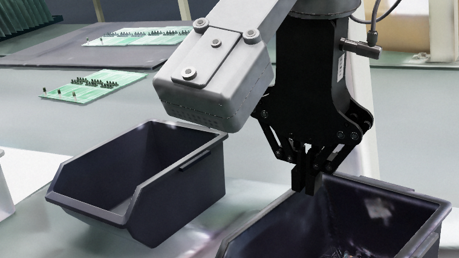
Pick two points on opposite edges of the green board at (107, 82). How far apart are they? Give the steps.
Actual size ≈ 16.8 cm
Edge pixels: (51, 99), (138, 73)
Size in pixels = √((138 − 51)² + (99 − 73)²) = 91 px
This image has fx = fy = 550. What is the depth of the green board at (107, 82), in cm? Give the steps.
Distance = focal length × actual size ÷ size in pixels = 550 × 16.8 ÷ 91 = 101.5 cm
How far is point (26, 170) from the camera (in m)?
0.729
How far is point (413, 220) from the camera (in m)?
0.433
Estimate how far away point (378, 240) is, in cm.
46.3
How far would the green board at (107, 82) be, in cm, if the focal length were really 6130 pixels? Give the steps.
Distance = focal length × actual size ÷ size in pixels = 6130 × 16.8 ÷ 91 = 1131.7 cm
